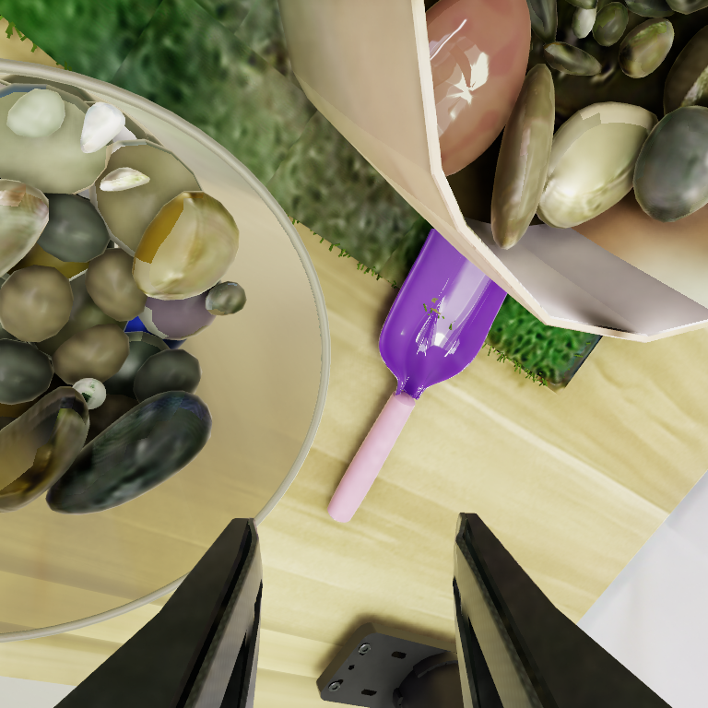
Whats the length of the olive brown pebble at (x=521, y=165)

6.4cm

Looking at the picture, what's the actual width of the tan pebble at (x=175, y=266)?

3.1cm

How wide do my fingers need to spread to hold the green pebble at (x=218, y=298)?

1.6cm

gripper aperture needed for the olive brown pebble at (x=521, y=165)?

1.8cm

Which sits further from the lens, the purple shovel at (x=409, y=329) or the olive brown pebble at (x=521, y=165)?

the purple shovel

